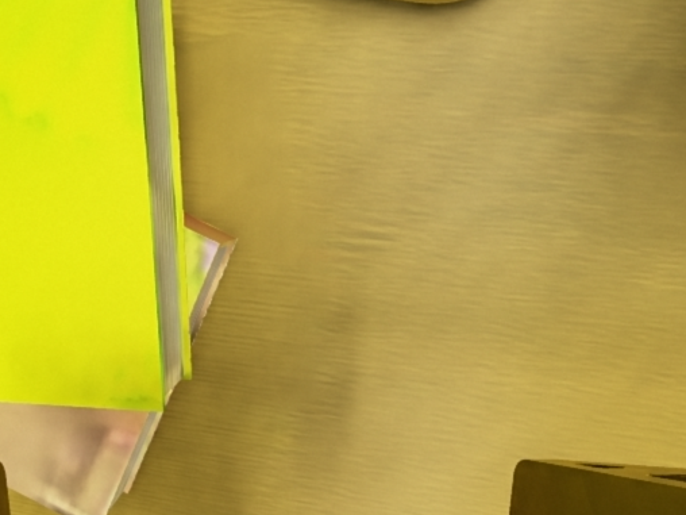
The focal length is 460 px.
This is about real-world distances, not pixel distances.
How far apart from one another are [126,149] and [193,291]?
0.227ft

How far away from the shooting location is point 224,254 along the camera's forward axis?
23.5 centimetres

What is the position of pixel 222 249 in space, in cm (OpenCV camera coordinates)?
(-6.4, -0.2, 22.3)

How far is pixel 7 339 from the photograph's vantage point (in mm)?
161

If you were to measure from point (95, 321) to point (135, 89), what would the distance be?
0.084 meters

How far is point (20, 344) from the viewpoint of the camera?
0.161m

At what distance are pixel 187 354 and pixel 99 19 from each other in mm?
133

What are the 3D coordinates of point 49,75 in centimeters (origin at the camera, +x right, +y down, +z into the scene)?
(-10.4, -6.2, 15.3)

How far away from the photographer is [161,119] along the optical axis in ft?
0.591

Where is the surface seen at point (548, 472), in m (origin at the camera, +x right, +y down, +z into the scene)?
(0.031, 0.035, 0.077)

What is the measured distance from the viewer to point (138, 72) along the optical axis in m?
0.154

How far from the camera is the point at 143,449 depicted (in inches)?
9.63

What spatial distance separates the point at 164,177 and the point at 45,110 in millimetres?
47

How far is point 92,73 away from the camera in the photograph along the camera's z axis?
0.504ft

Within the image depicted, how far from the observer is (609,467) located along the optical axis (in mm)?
76

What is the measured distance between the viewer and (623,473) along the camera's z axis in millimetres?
66
